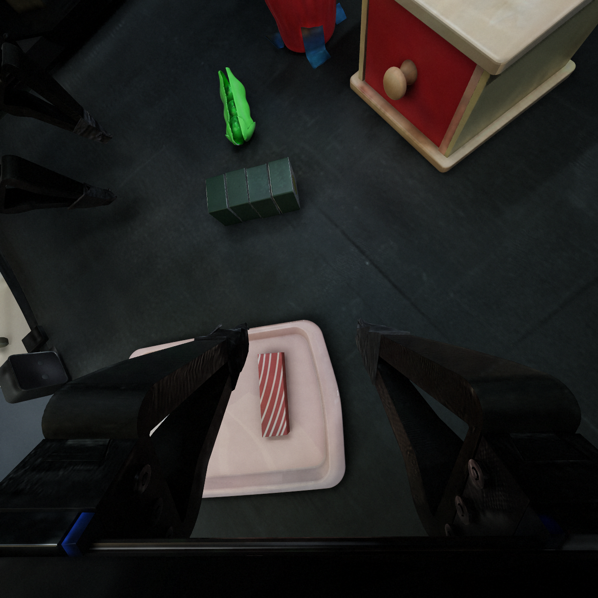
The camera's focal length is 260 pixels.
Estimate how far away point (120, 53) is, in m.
0.38
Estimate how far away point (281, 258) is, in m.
0.28
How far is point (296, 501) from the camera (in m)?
0.25
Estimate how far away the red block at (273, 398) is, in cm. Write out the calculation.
Actual span ≈ 7.5 cm
Opposite edges: (270, 353), (276, 435)
Apparent span = √((276 - 270)² + (435 - 353)²) = 82 px
Depth = focal length × actual span / apparent span = 260 × 7.5 / 82 = 23.8 cm
